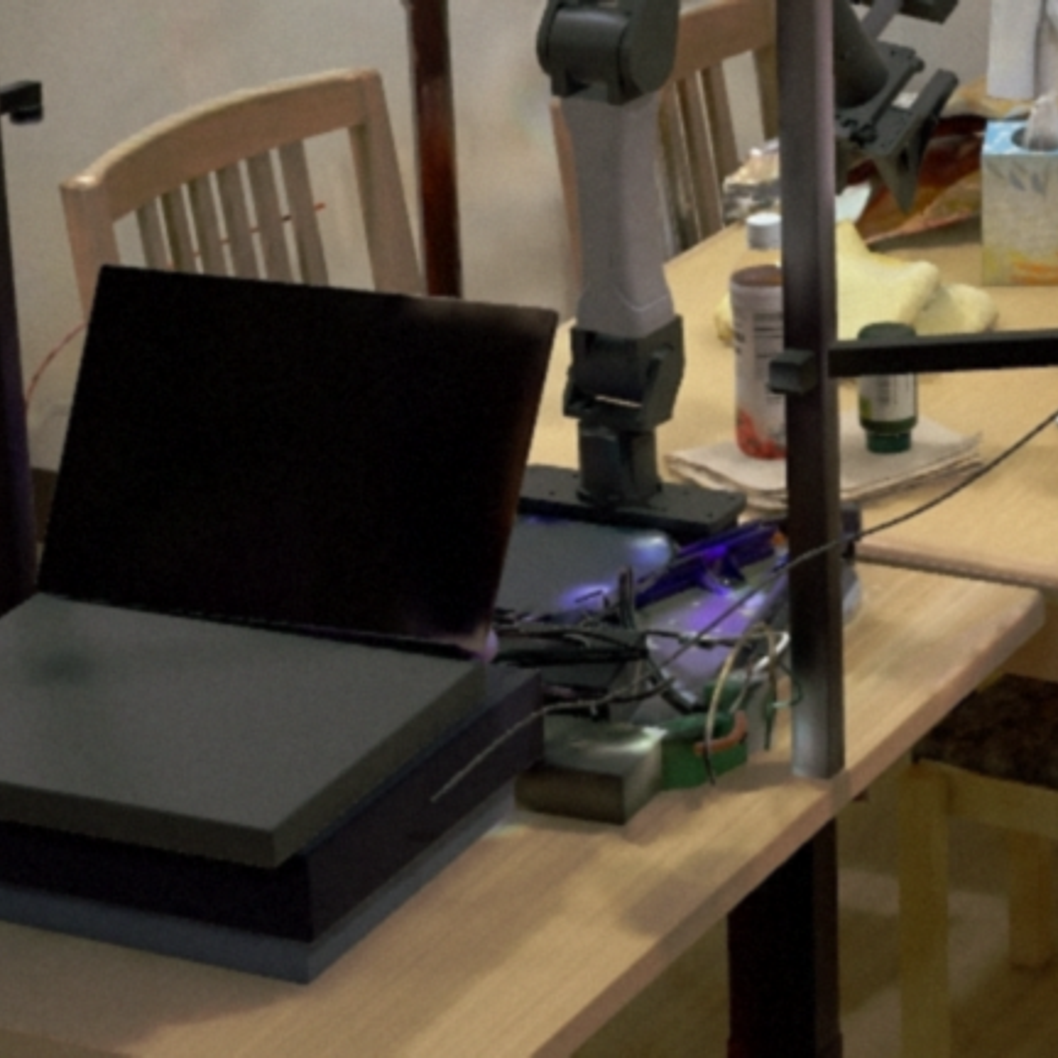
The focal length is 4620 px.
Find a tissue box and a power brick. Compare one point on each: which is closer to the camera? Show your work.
Tissue box: at (1044, 199), depth ≈ 430.8 cm
Power brick: at (608, 755), depth ≈ 324.9 cm
Compare the depths: 324.9 < 430.8
Closer to the camera: power brick
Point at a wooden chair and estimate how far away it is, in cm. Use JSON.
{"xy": [123, 187], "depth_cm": 454.5}
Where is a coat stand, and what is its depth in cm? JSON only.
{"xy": [442, 138], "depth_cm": 509.1}
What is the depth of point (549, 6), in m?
3.576
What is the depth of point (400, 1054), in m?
2.935
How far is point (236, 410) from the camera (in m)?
3.297
